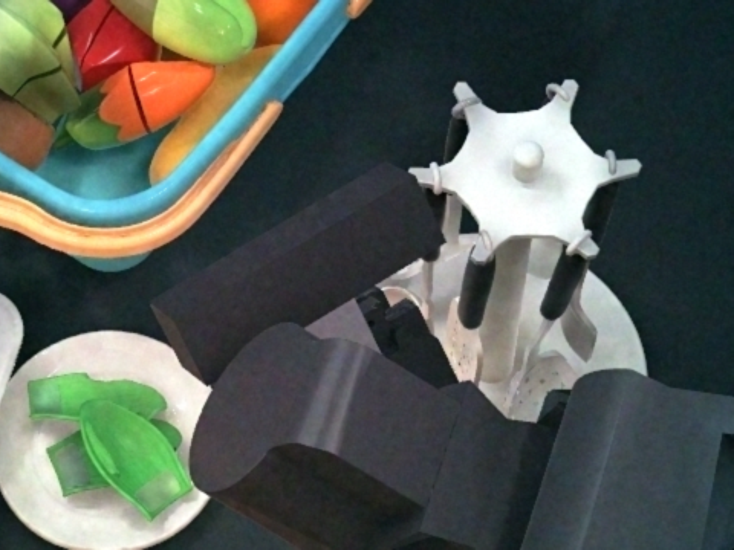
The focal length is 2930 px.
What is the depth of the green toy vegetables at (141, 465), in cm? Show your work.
True size ≈ 5.5 cm
Edges: (90, 400), (171, 504)
Apparent size = sqrt((171 - 90)^2 + (504 - 400)^2) = 132 px
Distance from the camera = focal length * true size / apparent size = 2930 * 5.5 / 132 = 122.1 cm
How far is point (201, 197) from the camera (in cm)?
115.3
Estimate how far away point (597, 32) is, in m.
1.329
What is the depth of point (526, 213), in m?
1.066
